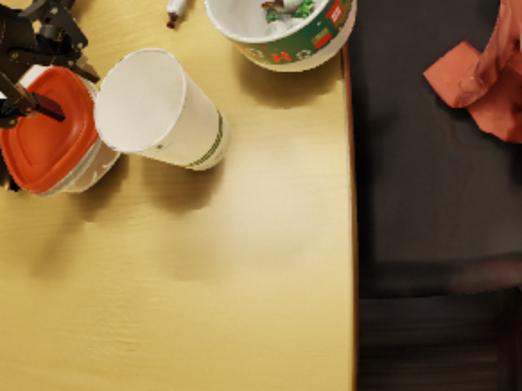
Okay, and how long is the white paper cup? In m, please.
approx. 0.121 metres
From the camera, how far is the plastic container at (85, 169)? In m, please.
approx. 0.497 metres
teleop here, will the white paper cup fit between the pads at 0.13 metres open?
yep
